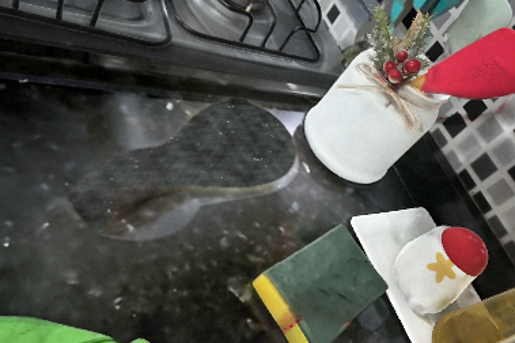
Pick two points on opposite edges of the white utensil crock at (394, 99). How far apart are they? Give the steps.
Real size ≈ 11.0 cm
Edges: (344, 70), (434, 122)
Size in pixels = sqrt((434 - 344)^2 + (122 - 70)^2) = 104 px
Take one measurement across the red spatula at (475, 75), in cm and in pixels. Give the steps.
Real size ≈ 5.3 cm
Edges: (461, 49), (488, 99)
Size in pixels = sqrt((488 - 461)^2 + (99 - 49)^2) = 57 px
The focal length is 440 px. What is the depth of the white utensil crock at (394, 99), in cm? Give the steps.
Depth = focal length * real size / size in pixels = 440 * 11.0 / 104 = 46.5 cm
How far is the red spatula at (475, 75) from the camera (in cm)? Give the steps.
Depth = focal length * real size / size in pixels = 440 * 5.3 / 57 = 40.9 cm
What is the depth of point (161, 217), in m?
0.357
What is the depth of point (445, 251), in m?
0.416
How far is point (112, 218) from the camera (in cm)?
33.4
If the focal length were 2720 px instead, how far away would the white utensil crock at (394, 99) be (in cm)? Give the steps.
Depth = focal length * real size / size in pixels = 2720 * 11.0 / 104 = 287.7 cm
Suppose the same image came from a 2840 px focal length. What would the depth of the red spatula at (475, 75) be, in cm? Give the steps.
Depth = focal length * real size / size in pixels = 2840 * 5.3 / 57 = 264.1 cm
